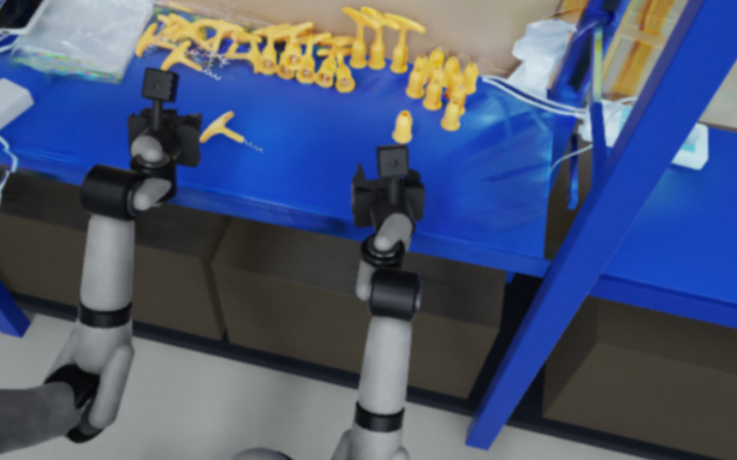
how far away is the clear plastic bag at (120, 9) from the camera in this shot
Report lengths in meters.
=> roughly 1.280 m
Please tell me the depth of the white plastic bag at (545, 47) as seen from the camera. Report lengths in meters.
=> roughly 1.158 m
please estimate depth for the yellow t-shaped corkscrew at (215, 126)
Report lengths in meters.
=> roughly 1.123 m
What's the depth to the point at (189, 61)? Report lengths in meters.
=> roughly 1.213 m
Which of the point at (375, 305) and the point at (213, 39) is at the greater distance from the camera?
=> the point at (213, 39)
